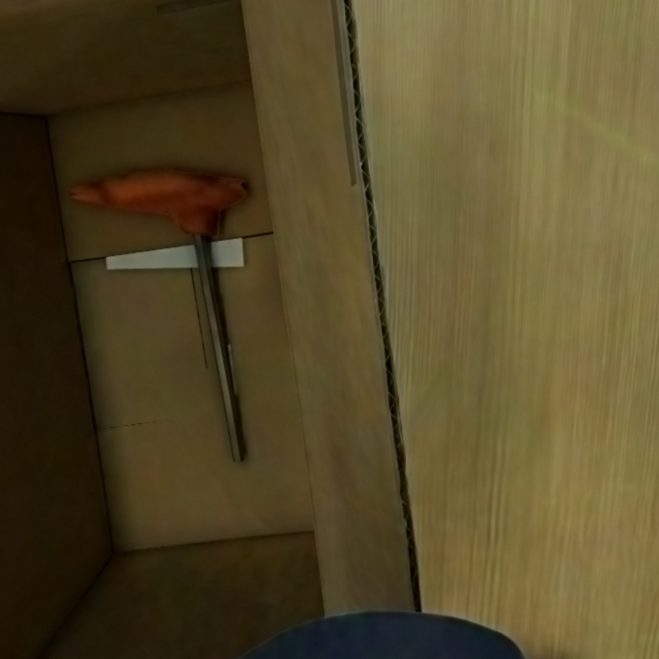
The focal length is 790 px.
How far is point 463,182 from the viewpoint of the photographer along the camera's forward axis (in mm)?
546

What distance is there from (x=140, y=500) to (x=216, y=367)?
0.414 feet

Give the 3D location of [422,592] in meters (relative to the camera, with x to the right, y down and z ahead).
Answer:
(0.073, 0.206, 0.606)

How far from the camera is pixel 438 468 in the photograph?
0.59 m

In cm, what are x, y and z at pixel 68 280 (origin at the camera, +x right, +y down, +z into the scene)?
(-18.5, -3.4, 57.3)

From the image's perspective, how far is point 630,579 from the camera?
588 millimetres

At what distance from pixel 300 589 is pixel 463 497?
14.9cm

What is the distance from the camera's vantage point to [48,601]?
505 millimetres

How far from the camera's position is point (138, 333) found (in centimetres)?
58.3

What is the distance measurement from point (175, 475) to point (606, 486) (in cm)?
32.3

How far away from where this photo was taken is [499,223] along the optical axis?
549mm

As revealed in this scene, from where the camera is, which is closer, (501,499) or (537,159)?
(537,159)

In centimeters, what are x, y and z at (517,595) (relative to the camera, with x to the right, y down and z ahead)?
(14.6, 20.7, 59.9)

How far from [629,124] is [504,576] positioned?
33.8 cm

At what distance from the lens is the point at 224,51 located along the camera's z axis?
404mm

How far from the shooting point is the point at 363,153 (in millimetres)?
202

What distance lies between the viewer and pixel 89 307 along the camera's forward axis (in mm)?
582

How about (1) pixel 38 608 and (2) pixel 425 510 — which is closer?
(1) pixel 38 608

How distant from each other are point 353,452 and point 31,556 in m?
0.33

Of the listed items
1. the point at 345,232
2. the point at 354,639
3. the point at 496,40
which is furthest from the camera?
the point at 496,40

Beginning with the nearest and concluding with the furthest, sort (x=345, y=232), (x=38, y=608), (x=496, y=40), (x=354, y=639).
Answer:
(x=354, y=639) < (x=345, y=232) < (x=38, y=608) < (x=496, y=40)

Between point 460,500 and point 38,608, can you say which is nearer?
point 38,608

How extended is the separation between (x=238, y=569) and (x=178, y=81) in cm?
32.6
